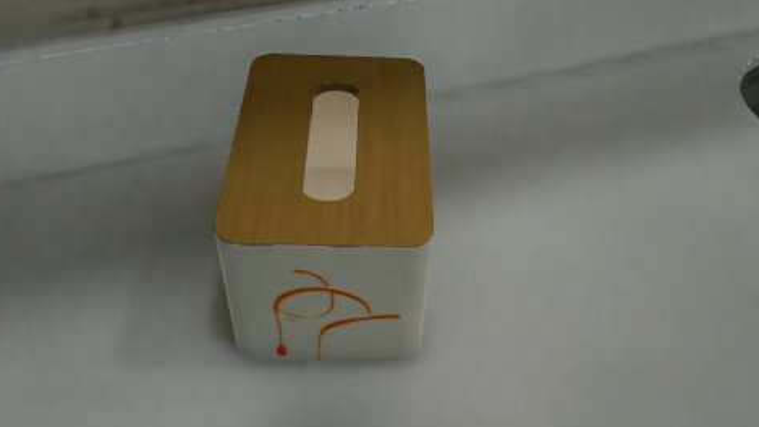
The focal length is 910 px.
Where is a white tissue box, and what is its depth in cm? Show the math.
Pixel: (316, 304)
Opposite edges: (226, 297), (425, 297)
Size in the image = 425 − 226 = 199 px
True size ≈ 11.7 cm
Depth = focal length × true size ÷ size in the image = 910 × 11.7 ÷ 199 = 53.5 cm
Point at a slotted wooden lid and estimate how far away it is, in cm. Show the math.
Pixel: (402, 160)
Opposite edges: (231, 148), (430, 152)
Size in the image = √((430 − 231)² + (152 − 148)²) = 199 px
True size ≈ 12.4 cm
Depth = focal length × true size ÷ size in the image = 910 × 12.4 ÷ 199 = 56.7 cm
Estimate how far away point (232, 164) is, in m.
0.555
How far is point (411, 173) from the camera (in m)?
0.559
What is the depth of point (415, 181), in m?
0.553
